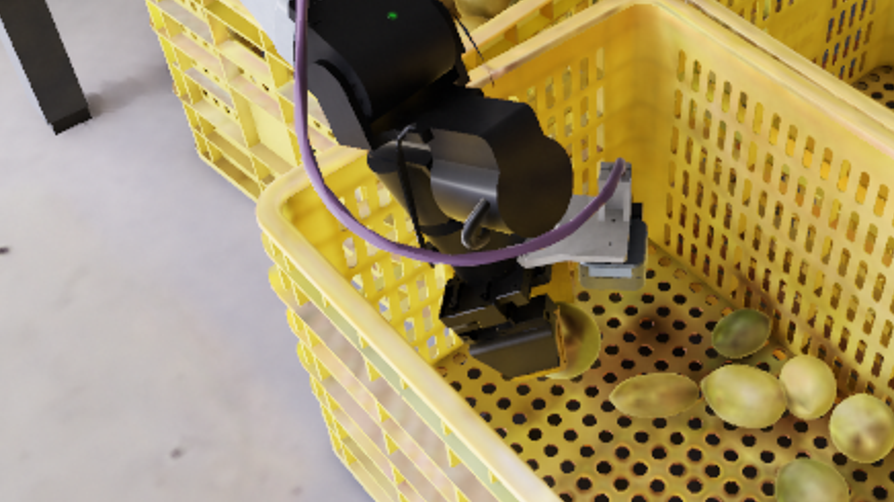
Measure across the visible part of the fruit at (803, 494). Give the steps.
Actual span ≈ 5.0 cm
Edges: (775, 494), (848, 494)
Span in the image = 848 − 775 = 73 px
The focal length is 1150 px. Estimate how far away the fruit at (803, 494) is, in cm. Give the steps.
Depth = focal length × actual span / span in the image = 1150 × 5.0 / 73 = 78.8 cm
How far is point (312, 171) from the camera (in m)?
0.588
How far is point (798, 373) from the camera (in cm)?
86.9
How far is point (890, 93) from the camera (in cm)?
115.8
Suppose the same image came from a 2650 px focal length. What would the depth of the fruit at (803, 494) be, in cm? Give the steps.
Depth = focal length × actual span / span in the image = 2650 × 5.0 / 73 = 181.5 cm
